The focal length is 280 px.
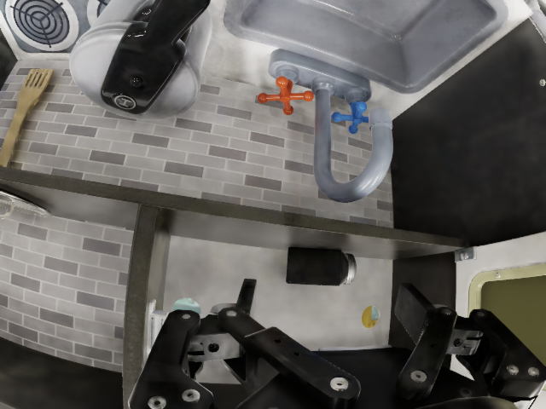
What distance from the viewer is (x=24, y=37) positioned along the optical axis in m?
0.208

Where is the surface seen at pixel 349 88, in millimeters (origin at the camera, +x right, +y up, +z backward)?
(91, 138, -299)

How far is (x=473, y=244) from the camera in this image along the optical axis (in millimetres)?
225

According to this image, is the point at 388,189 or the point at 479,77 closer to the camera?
the point at 479,77

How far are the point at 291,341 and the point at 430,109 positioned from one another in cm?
34.3

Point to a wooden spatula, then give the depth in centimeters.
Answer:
(38, 77), 23.9 centimeters

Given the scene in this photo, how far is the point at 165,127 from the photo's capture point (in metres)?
0.292

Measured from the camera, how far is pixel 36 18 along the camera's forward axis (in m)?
0.186

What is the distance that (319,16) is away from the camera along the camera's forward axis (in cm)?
26.6

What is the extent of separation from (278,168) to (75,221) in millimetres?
238

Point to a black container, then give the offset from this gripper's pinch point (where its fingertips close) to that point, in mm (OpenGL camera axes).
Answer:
(335, 270), offset (24, -8, -82)

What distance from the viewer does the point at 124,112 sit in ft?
0.792

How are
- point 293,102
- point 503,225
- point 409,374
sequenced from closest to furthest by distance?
1. point 409,374
2. point 503,225
3. point 293,102

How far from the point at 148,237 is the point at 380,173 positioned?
6.78 inches

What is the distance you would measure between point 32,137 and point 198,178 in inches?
8.75

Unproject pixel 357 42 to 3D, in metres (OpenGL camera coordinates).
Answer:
(0.101, 0.195, -0.281)

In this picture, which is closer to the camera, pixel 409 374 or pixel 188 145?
pixel 409 374

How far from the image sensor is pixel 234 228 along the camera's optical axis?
19.7 centimetres

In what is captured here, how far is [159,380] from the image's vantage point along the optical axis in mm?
65
